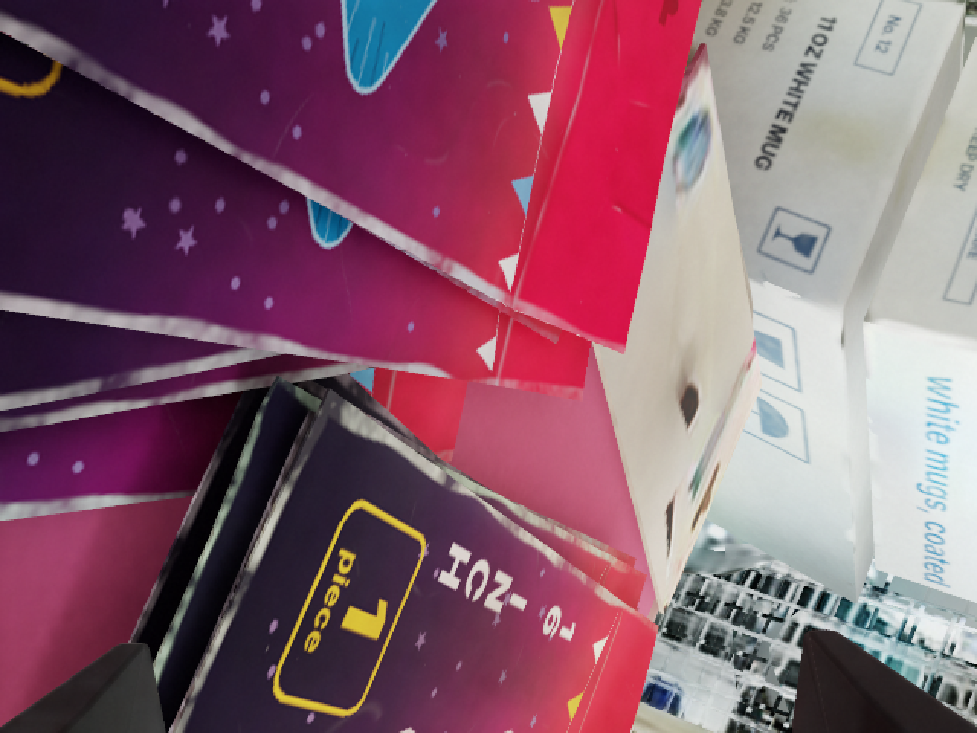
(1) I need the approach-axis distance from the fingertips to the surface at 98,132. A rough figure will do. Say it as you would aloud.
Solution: Six centimetres
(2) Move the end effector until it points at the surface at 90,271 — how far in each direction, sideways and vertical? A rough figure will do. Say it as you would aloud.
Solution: Left five centimetres; up two centimetres
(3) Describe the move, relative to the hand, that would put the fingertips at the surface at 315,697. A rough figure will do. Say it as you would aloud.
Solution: Left three centimetres; down seven centimetres; forward eight centimetres
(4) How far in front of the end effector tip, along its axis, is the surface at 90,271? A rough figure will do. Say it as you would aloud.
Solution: Six centimetres
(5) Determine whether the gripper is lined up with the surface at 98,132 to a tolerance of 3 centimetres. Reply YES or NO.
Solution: NO
